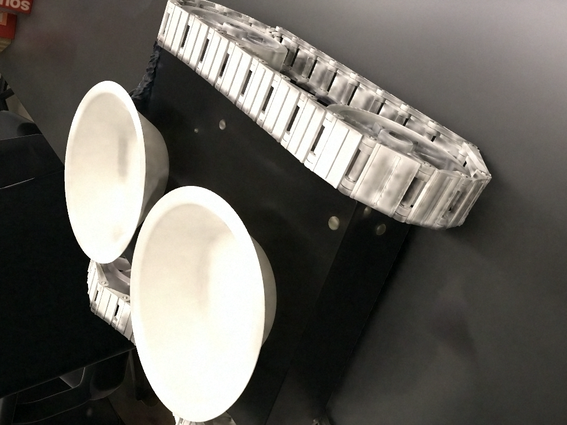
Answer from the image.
At what distance from the camera does the white bowl at 179,253 appear? (in inches) Leave out the unit. Answer: 12
At what distance from the camera does pixel 489,98 appear? (in inches) Leave out the unit. Answer: 10
At what distance from the camera does pixel 433,246 appear? (in inches) Leave out the unit. Answer: 11
At what distance from the camera does pixel 147,125 appear? (in inches) Leave out the unit. Answer: 13
At what distance from the camera does pixel 63,159 appear? (in inches) Leave out the unit. Answer: 27
At what distance from the camera does pixel 305,415 appear? (in inches) Leave out the unit. Answer: 13
How much distance separates the camera from pixel 556,295? (in inches) Leave out the unit. Answer: 9
Distance between pixel 147,125 and the white bowl at 179,253 please
(in inches) Leave out the unit. Answer: 3
